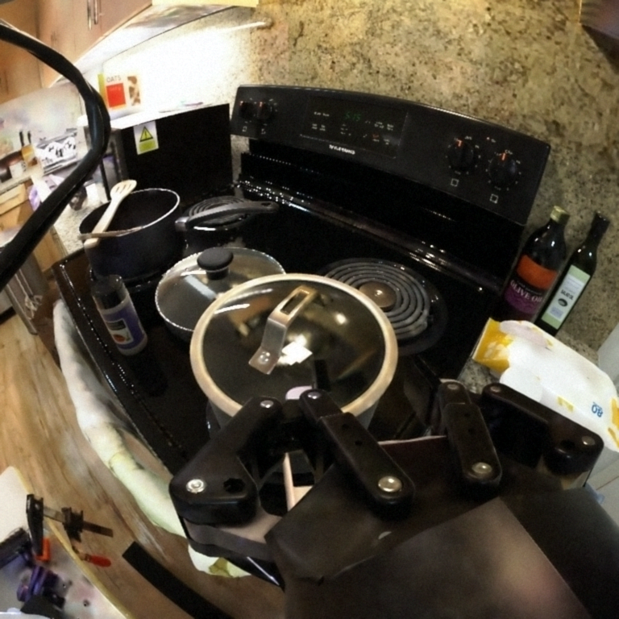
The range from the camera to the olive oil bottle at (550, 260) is 16 in.
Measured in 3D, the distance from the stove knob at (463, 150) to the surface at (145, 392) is 23 in.
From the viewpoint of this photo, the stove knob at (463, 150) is 17 in away.
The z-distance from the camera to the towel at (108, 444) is 14 in.
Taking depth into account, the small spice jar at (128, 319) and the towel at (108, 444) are 7 in apart.
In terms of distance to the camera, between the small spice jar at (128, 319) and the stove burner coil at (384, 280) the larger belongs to the stove burner coil.
